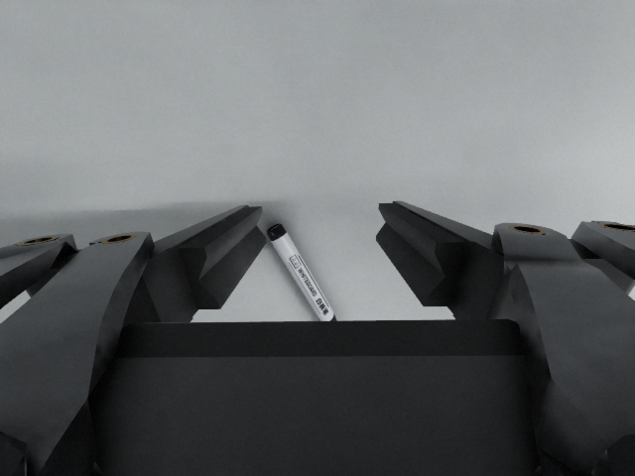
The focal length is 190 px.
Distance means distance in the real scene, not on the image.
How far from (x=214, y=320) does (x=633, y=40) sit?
467mm

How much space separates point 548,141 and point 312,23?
245 mm

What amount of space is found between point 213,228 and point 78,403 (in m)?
0.061

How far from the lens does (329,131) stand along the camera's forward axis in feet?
0.502

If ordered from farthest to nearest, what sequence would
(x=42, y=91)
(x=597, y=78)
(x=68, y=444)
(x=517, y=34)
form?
1. (x=597, y=78)
2. (x=517, y=34)
3. (x=42, y=91)
4. (x=68, y=444)

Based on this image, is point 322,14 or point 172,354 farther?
point 322,14

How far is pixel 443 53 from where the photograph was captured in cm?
15.4

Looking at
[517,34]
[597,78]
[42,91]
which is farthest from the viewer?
[597,78]

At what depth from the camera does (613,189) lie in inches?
8.92

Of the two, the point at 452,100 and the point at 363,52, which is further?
the point at 452,100

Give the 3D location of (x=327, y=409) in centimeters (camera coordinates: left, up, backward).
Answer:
(-0.1, -1.4, -1.6)

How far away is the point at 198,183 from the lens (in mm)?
145

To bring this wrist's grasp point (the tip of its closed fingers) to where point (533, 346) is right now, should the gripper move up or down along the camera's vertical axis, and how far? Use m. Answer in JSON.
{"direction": "down", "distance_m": 0.020}

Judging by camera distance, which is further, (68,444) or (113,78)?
(113,78)

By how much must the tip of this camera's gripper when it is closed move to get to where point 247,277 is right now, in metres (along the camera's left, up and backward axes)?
(0.063, -0.045, -0.057)

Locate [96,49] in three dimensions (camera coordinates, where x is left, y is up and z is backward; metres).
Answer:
(0.133, 0.114, -0.117)

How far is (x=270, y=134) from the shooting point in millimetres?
146

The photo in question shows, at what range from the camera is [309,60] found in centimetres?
13.8

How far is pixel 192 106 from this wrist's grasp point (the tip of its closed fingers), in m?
0.119

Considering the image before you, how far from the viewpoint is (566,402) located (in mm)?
13

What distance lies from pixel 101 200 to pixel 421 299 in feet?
0.671

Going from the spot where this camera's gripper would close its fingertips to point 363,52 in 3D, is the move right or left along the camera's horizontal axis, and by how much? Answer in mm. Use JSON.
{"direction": "right", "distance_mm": 32}

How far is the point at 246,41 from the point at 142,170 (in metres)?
0.113

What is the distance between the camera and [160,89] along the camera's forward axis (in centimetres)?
12.7

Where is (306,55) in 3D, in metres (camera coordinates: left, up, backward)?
(0.008, 0.129, -0.137)

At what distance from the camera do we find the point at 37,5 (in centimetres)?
10.8

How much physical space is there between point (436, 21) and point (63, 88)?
257mm
